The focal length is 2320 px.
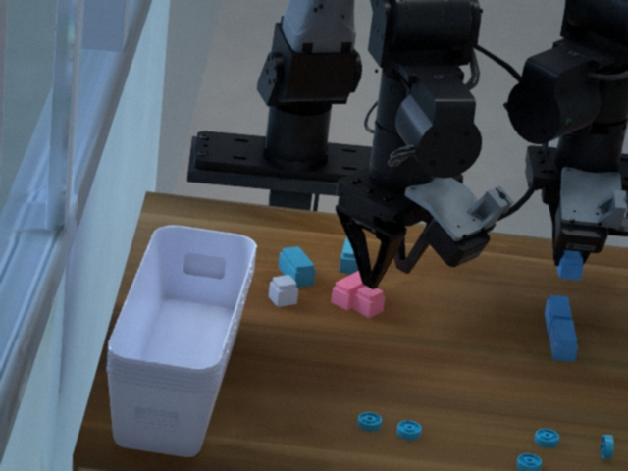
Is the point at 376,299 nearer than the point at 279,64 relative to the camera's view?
Yes

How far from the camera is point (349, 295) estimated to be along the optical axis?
82.05 inches

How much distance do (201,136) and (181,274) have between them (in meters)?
0.343

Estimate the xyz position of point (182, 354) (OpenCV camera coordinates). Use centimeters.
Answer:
(-11.1, 10.0, 195.0)

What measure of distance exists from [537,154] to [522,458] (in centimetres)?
31.9

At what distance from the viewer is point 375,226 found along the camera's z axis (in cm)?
200.6

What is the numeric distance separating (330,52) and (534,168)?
270 mm

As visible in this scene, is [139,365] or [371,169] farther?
[371,169]

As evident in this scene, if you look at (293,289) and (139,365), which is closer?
(139,365)

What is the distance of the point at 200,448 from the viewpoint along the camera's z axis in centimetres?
185.7

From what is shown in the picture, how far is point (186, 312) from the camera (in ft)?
6.604

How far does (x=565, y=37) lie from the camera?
2008mm

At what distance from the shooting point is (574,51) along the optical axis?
198.3 centimetres

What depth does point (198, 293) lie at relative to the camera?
202.4cm

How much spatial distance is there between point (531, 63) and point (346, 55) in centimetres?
30.9

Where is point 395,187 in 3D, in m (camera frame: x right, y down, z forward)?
(0.071, -0.041, 2.004)

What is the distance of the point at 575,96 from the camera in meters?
1.965
